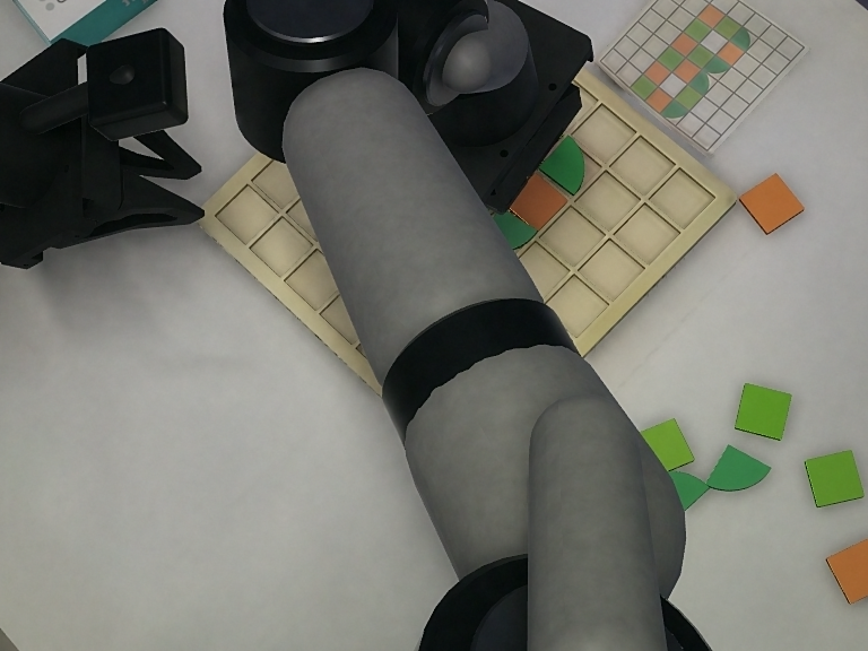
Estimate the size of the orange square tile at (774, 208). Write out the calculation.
Real size ~ 2.7 cm
Opposite edges: (758, 184), (785, 223)
Apparent size = sqrt((785 - 758)**2 + (223 - 184)**2) = 47 px
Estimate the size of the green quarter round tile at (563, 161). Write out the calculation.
Real size ~ 2.4 cm
Opposite edges: (552, 151), (583, 178)
Apparent size = sqrt((583 - 552)**2 + (178 - 151)**2) = 41 px
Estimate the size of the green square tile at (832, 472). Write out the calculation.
Real size ~ 2.6 cm
Opposite edges: (828, 454), (839, 502)
Apparent size = sqrt((839 - 828)**2 + (502 - 454)**2) = 49 px
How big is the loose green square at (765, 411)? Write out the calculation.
Real size ~ 2.6 cm
Opposite edges: (739, 405), (786, 417)
Apparent size = sqrt((786 - 739)**2 + (417 - 405)**2) = 49 px
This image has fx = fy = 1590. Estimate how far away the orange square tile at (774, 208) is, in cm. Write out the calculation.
Depth = focal length * real size / apparent size = 1590 * 2.7 / 47 = 91.3 cm
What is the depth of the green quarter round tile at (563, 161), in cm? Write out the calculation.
Depth = focal length * real size / apparent size = 1590 * 2.4 / 41 = 93.1 cm
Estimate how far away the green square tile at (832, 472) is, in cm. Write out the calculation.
Depth = focal length * real size / apparent size = 1590 * 2.6 / 49 = 84.4 cm
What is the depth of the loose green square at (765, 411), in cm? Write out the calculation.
Depth = focal length * real size / apparent size = 1590 * 2.6 / 49 = 84.4 cm
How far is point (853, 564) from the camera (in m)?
0.834
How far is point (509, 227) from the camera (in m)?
0.895
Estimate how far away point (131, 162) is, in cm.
84.5
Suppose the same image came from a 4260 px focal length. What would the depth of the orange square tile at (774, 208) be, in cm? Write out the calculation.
Depth = focal length * real size / apparent size = 4260 * 2.7 / 47 = 244.7 cm
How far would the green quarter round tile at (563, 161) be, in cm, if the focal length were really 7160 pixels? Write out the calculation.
Depth = focal length * real size / apparent size = 7160 * 2.4 / 41 = 419.1 cm
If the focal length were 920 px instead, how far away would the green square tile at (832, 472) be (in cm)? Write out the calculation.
Depth = focal length * real size / apparent size = 920 * 2.6 / 49 = 48.8 cm
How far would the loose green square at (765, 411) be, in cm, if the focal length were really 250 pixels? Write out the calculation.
Depth = focal length * real size / apparent size = 250 * 2.6 / 49 = 13.3 cm
